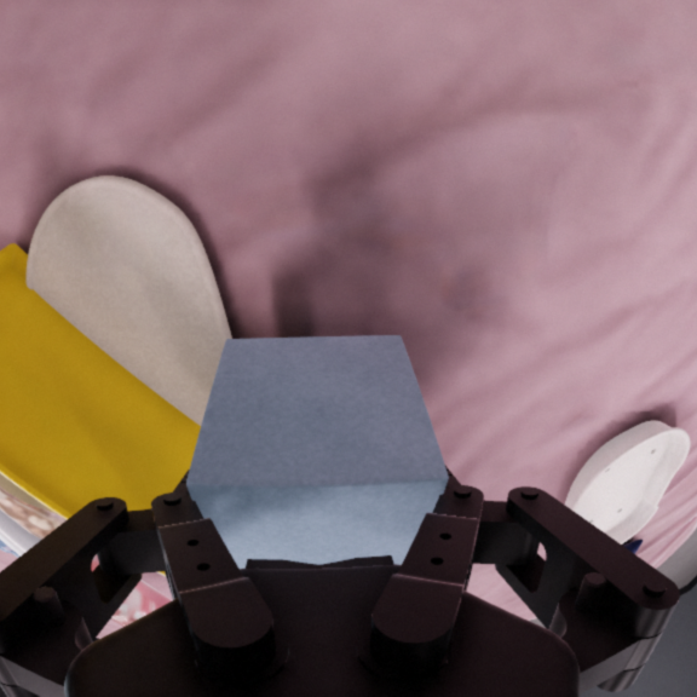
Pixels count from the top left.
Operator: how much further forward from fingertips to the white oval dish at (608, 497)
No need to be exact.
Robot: 4 in
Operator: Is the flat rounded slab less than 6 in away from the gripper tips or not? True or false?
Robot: true
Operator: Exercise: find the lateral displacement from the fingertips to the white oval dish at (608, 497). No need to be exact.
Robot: 10 in to the right
